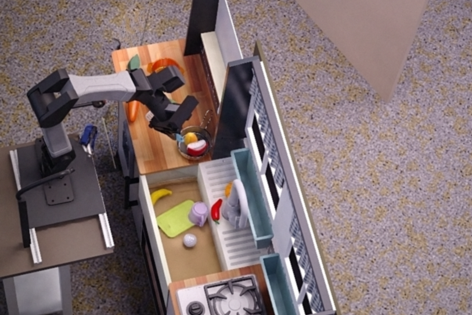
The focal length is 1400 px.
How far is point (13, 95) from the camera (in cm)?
443.2
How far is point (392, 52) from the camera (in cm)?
436.1
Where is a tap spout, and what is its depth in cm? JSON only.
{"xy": [234, 192], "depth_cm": 361.5}
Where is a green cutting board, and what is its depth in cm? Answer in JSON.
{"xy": [178, 224], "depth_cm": 380.7}
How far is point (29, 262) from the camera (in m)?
3.630
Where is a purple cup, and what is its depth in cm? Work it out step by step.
Location: (197, 210)
Endpoints: (193, 224), (204, 202)
Size in pixels = √((204 − 193)² + (224 − 202)²) = 25 px
Physical size ≈ 6.7 cm
Distance from the camera = focal length × physical size ÷ size in pixels = 1400 × 6.7 ÷ 25 = 375.2 cm
